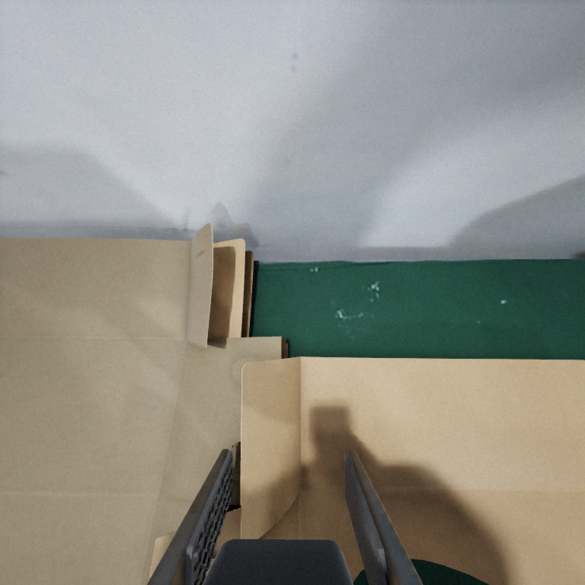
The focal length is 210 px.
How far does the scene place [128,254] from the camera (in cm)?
19.3

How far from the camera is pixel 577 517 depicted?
0.145 meters

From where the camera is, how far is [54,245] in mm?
193

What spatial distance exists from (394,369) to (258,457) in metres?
0.113

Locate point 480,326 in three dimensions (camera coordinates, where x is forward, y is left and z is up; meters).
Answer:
(0.198, -0.173, -0.031)

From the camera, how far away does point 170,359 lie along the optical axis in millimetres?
183

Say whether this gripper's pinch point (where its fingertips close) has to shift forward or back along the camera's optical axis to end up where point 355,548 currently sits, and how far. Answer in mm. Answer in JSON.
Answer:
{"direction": "forward", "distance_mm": 19}

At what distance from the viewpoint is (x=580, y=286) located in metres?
0.213

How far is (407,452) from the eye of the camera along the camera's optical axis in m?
0.155

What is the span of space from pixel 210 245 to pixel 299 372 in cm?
11.7

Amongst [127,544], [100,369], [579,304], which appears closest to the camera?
[127,544]

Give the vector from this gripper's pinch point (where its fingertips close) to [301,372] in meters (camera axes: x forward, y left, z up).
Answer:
(0.044, -0.009, 0.041)

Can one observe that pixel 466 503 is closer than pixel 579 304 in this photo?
Yes

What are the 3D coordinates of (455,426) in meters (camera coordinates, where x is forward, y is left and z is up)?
(0.157, -0.120, -0.099)

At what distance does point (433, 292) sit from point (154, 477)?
10.95 inches

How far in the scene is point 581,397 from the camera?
0.527 ft

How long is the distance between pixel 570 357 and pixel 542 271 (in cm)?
8.6

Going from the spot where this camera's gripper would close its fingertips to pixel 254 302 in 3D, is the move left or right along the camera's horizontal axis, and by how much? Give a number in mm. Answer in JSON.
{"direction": "left", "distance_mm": 34}

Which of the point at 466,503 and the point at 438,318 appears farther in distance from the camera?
the point at 438,318

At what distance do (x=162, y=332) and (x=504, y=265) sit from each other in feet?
1.122

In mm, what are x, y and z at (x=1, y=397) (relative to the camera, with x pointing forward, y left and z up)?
(172, 233, -84)

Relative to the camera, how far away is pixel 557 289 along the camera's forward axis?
0.212 metres

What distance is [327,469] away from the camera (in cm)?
15.4

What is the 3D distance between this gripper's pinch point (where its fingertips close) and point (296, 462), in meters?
0.031

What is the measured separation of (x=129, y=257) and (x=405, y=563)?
251 mm

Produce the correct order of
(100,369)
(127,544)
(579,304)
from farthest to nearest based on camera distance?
1. (579,304)
2. (100,369)
3. (127,544)

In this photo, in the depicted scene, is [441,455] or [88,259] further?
[88,259]
